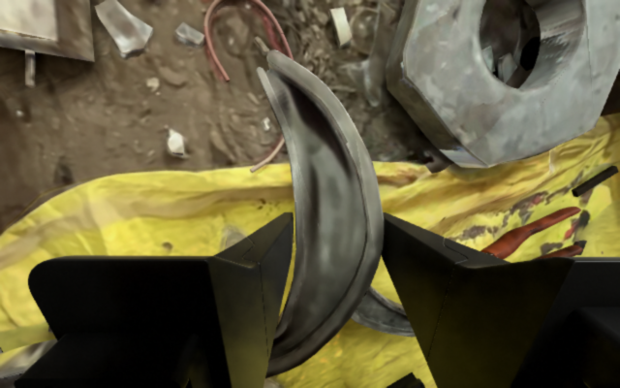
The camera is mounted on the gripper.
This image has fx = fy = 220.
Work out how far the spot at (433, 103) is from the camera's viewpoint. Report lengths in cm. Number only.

14.3

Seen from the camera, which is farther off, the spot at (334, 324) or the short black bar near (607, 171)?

short black bar near (607, 171)

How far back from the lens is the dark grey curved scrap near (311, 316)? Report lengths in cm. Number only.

10.3

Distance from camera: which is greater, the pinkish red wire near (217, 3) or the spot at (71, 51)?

pinkish red wire near (217, 3)

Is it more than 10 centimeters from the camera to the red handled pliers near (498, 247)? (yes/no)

Yes

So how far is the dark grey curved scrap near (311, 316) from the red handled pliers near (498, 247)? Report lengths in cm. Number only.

21.9

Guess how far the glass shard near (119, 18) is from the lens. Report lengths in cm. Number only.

14.5

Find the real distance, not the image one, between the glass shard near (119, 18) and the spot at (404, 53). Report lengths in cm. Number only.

18.3

